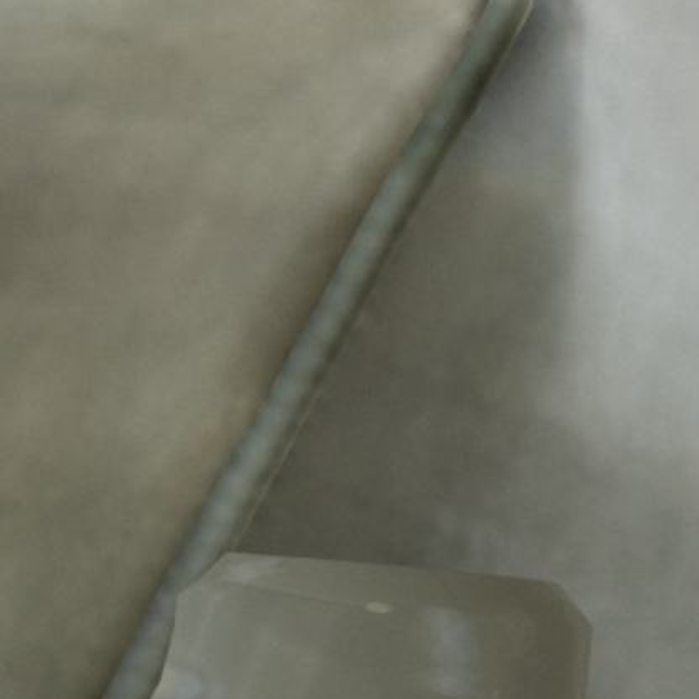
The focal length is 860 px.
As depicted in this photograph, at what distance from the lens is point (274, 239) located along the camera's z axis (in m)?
0.093

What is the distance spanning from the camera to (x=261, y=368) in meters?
0.091

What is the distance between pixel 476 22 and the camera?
115mm

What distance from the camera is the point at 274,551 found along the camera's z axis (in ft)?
0.492

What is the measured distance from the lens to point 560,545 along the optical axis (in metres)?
0.140

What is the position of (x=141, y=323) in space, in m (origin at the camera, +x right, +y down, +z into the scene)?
(-0.021, -0.003, 0.085)

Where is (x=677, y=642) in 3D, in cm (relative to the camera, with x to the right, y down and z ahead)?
(5.6, 4.9, 13.2)

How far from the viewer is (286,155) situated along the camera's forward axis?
0.096 metres

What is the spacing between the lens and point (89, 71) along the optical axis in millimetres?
92

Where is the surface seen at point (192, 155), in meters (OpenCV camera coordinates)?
(-0.017, -0.022, 0.092)

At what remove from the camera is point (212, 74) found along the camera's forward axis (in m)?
0.096

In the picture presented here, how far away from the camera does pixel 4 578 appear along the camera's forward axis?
75mm
